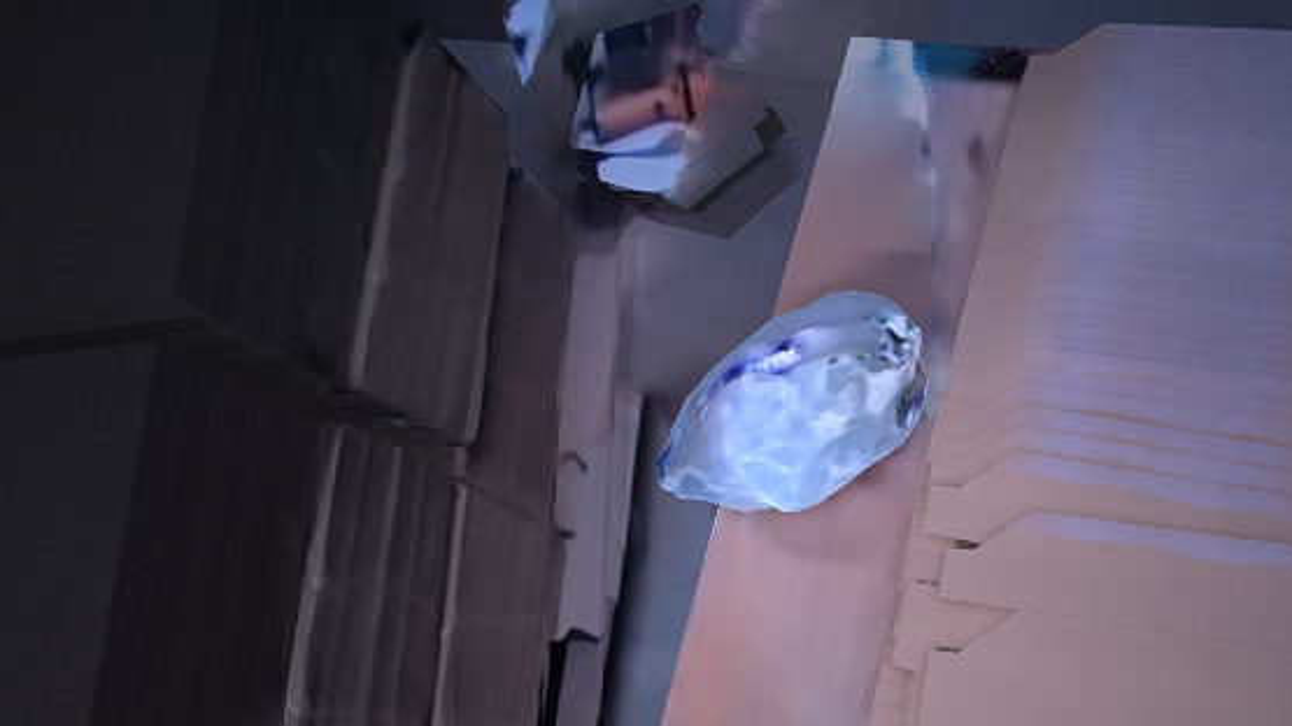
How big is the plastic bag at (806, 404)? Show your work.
Actual span ≈ 29.9 cm
Endpoints: (690, 497), (911, 321)
Span in pixels = √((911 − 690)² + (497 − 321)²) = 283 px
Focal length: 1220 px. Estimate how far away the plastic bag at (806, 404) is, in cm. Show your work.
Distance = focal length × actual span / span in pixels = 1220 × 29.9 / 283 = 128.9 cm
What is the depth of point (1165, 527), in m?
1.115
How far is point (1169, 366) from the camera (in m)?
1.171
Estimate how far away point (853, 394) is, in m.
1.204
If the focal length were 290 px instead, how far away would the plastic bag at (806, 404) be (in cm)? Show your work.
Distance = focal length × actual span / span in pixels = 290 × 29.9 / 283 = 30.6 cm
